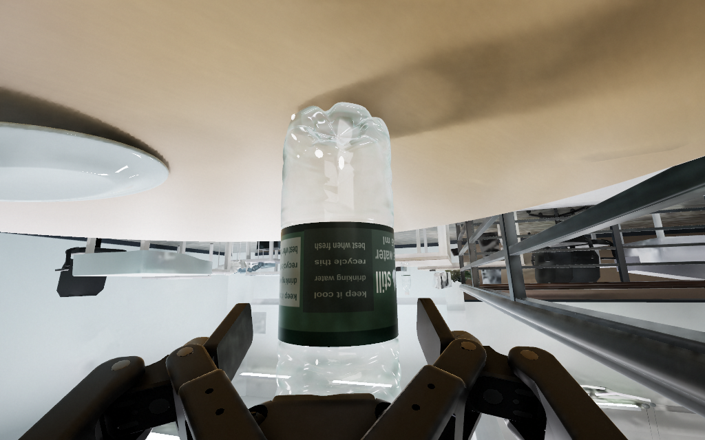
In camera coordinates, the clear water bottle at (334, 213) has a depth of 13.6 centimeters.
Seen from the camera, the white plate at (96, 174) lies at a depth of 20.2 centimeters.
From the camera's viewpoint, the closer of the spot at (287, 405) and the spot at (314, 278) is the spot at (287, 405).
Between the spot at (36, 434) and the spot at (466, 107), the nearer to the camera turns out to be the spot at (36, 434).
